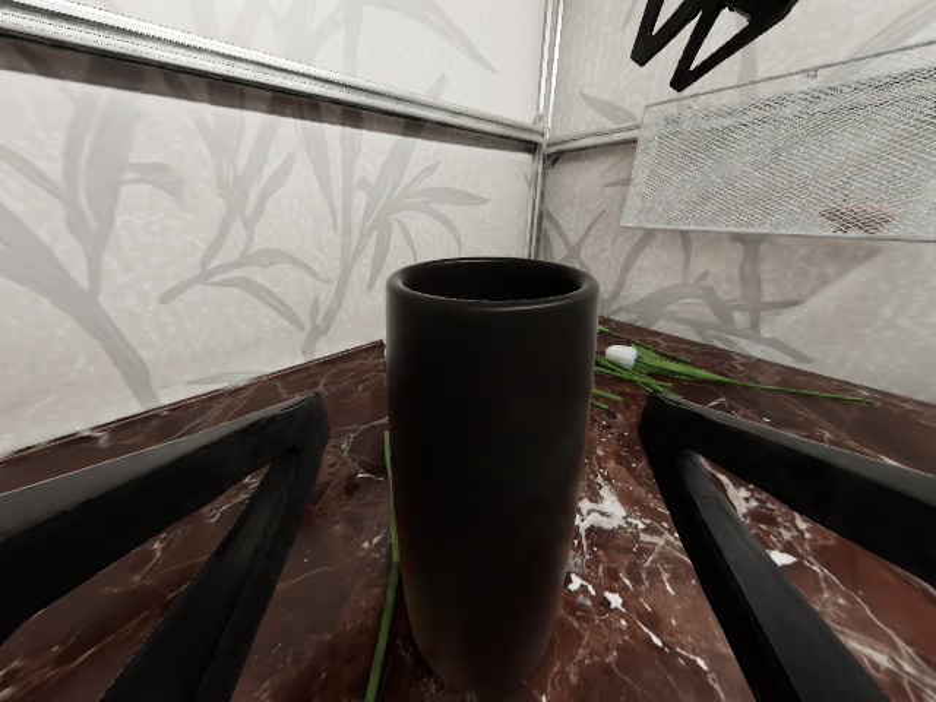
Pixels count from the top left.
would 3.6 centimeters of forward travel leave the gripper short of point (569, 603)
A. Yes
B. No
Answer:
B.
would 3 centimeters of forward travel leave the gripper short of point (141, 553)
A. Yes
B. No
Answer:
A.
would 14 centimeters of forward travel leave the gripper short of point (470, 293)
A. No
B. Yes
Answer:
A.
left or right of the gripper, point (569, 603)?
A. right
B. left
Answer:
A.
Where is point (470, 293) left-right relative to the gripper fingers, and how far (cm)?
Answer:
Left: 0.4 centimeters
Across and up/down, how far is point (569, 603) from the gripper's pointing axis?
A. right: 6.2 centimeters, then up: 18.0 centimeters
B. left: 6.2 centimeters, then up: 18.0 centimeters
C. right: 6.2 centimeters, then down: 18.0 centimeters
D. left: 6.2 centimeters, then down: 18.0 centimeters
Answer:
C.
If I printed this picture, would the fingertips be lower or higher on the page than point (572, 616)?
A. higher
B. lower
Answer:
A.
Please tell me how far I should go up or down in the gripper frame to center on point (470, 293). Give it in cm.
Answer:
Up: 1.8 centimeters
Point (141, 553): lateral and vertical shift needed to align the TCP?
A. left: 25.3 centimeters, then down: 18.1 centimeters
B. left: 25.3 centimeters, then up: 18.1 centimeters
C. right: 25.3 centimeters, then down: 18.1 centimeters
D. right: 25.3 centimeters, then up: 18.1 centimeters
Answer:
A.
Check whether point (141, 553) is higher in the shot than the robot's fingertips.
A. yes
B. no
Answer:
B.
